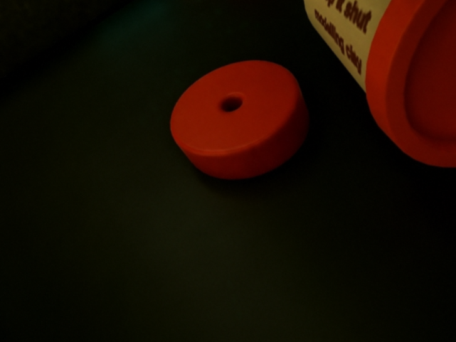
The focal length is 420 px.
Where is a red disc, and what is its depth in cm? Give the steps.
Location: (230, 130)
Edge pixels: (176, 143), (303, 98)
Apparent size = sqrt((303 - 176)^2 + (143 - 98)^2) = 135 px
Actual size ≈ 3.4 cm
Distance = focal length * actual size / apparent size = 420 * 3.4 / 135 = 10.6 cm
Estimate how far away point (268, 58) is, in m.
0.141
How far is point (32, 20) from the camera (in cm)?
17.6
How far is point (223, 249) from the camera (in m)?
0.098
